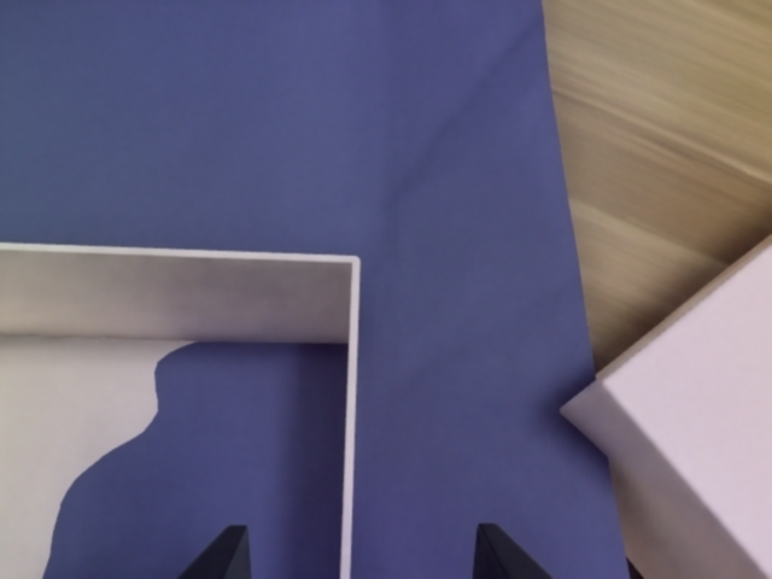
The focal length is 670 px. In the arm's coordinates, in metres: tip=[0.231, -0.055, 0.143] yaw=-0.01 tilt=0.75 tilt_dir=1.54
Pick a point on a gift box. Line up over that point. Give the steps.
Gift box: pixel (57, 417)
Spot straight below the gripper: (355, 554)
Gap right in the image ≈ -0.088 m
Gap up in the image ≈ 0.039 m
Image right, in the arm's axes = (cos(yaw), sin(yaw)) = (cos(-0.01), sin(-0.01)) = (1.000, -0.010)
Image up, in the arm's axes = (-sin(yaw), cos(yaw)) = (0.010, 1.000)
Move = gap right × image right + gap up × image up = -0.088 × (1.000, -0.010) + 0.039 × (0.010, 1.000) = (-0.088, 0.040) m
Goal = tip + move = (0.231, -0.055) + (-0.088, 0.040) = (0.143, -0.015) m
Length of the move = √((-0.088)² + 0.040²) = 0.097 m
Lined up already (within 0.02 m)? 0.097 ≥ 0.02, so no
